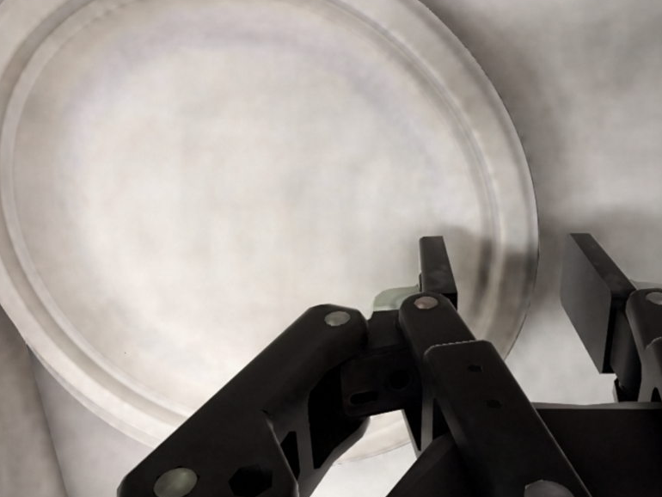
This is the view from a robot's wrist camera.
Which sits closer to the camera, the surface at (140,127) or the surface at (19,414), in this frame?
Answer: the surface at (140,127)
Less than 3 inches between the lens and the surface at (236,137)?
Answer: no
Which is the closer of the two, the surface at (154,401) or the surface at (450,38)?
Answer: the surface at (450,38)
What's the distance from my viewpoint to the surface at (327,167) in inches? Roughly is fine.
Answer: 7 inches
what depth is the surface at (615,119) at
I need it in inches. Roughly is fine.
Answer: 7 inches
